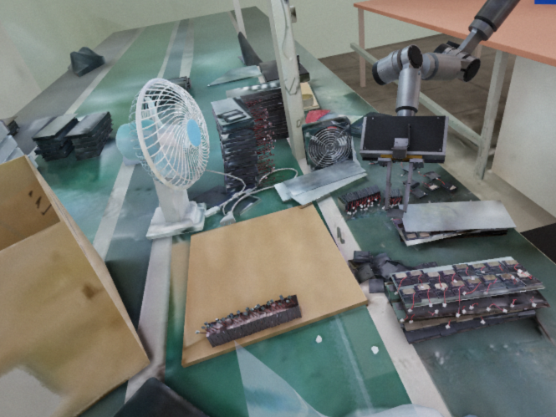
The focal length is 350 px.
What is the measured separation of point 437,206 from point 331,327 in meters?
0.34

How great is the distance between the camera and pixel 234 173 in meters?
0.89

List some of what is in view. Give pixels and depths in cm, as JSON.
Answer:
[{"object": "open box", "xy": [10, 344], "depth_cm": 43.5}]

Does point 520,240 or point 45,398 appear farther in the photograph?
point 520,240

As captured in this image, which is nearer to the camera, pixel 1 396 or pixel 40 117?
pixel 1 396

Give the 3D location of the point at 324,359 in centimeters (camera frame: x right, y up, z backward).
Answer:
(7.2, -22.6, -51.6)

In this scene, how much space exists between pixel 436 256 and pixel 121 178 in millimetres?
934

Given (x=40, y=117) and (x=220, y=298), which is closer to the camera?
(x=220, y=298)

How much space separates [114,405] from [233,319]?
0.677 ft

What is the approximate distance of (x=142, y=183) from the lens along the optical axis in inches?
42.18

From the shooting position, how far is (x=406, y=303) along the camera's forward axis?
48.9 centimetres

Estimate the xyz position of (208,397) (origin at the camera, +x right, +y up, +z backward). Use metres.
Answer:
(-0.097, -0.271, -0.507)

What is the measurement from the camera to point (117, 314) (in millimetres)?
505

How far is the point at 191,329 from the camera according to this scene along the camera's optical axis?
1.952ft

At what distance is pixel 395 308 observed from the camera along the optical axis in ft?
1.68

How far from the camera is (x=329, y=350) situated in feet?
1.73

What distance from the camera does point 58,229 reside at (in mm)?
421

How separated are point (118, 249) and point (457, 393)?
73.0 centimetres
